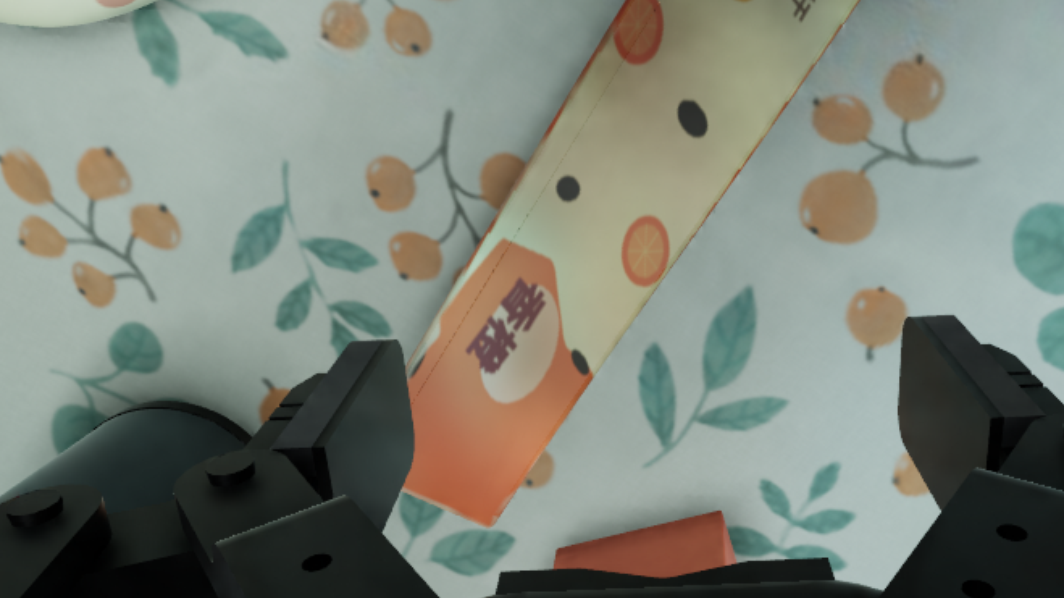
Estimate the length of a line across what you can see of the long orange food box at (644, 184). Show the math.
True span ≈ 4.9 cm
Opposite edges: (552, 123), (702, 223)
Span in pixels = √((702 − 552)² + (223 − 123)²) = 180 px
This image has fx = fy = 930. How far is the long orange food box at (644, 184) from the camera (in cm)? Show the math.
Depth = focal length × true span / span in pixels = 930 × 4.9 / 180 = 25.3 cm
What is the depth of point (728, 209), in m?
0.340
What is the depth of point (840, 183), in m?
0.337
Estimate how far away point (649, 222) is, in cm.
25.7
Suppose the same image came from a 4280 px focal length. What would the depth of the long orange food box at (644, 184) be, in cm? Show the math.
Depth = focal length × true span / span in pixels = 4280 × 4.9 / 180 = 116.5 cm
